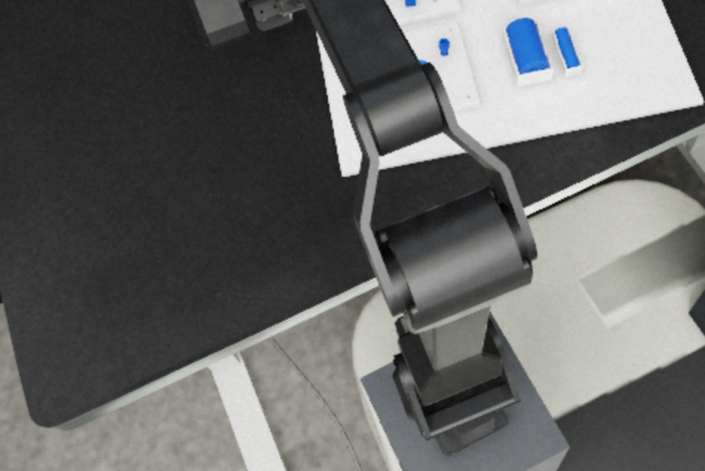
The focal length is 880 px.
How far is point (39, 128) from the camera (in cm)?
100.8
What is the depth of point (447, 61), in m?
0.967
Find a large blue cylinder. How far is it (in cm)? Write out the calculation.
Position in the image: (521, 28)
Edges: (517, 19), (534, 71)
Apparent size = sqrt((534 - 517)^2 + (71 - 19)^2) = 55 px
Actual size ≈ 6.1 cm
Distance from the camera = focal length * actual size / apparent size = 880 * 6.1 / 55 = 97.6 cm
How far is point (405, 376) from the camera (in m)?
0.693
